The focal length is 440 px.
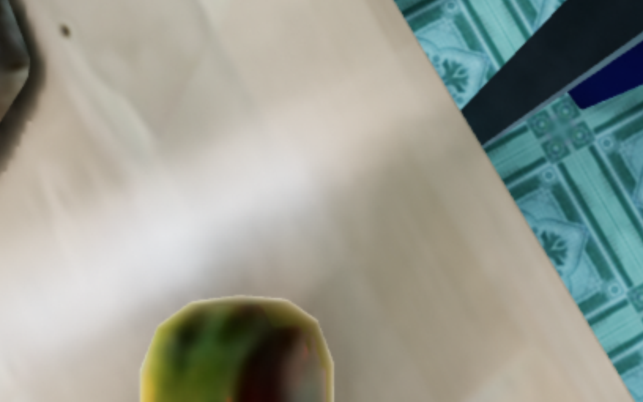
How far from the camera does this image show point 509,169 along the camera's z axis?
2.206ft

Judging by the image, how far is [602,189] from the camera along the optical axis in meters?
0.672

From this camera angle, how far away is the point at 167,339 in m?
0.053

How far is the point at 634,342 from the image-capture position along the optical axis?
0.638 m

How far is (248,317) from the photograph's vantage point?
5.4 centimetres

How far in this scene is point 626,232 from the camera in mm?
663

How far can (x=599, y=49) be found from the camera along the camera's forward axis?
0.886ft

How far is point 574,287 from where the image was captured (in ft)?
2.125
